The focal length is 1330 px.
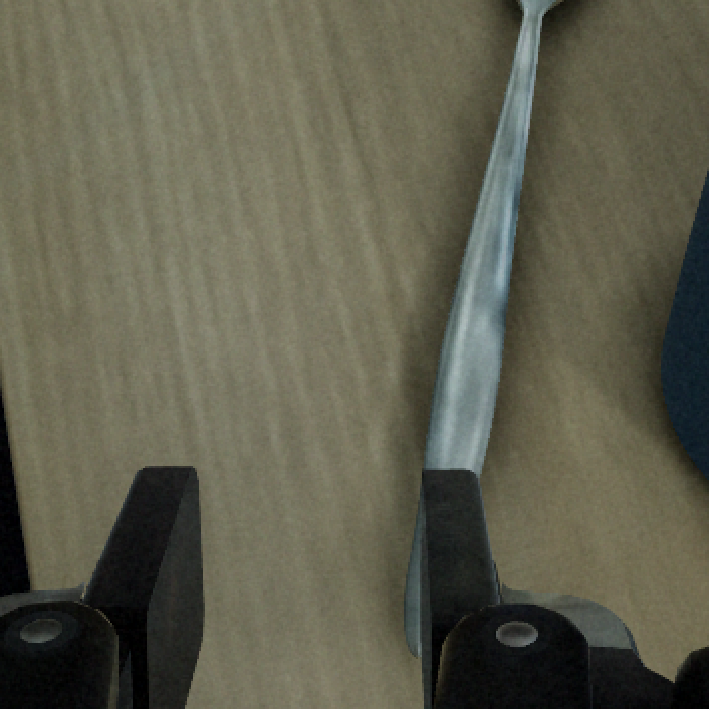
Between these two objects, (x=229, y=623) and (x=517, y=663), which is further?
(x=229, y=623)

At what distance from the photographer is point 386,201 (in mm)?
258

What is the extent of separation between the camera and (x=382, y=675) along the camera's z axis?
0.224 metres

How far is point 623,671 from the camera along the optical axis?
0.117 metres

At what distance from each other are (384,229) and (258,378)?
0.127 ft

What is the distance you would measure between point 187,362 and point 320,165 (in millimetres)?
48

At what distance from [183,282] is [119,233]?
0.054ft

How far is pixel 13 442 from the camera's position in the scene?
0.239 m

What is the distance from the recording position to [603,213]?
25.7cm

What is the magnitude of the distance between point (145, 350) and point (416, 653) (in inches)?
2.91

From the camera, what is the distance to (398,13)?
27.5 cm

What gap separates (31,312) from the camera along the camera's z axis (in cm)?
24.9

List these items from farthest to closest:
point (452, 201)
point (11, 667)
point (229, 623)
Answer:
point (452, 201), point (229, 623), point (11, 667)

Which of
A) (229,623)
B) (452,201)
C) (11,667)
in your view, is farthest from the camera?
(452,201)

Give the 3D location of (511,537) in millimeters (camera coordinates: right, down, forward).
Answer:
(27, 32, 233)

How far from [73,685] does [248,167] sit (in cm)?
16.8

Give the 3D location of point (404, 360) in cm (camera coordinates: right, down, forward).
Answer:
(0.9, 0.1, 24.5)

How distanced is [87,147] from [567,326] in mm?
101

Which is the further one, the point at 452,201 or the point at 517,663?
the point at 452,201

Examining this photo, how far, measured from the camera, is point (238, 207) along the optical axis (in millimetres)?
257

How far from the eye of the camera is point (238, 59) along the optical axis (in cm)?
27.0

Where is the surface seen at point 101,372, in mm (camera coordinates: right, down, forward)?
(-46, 3, 244)
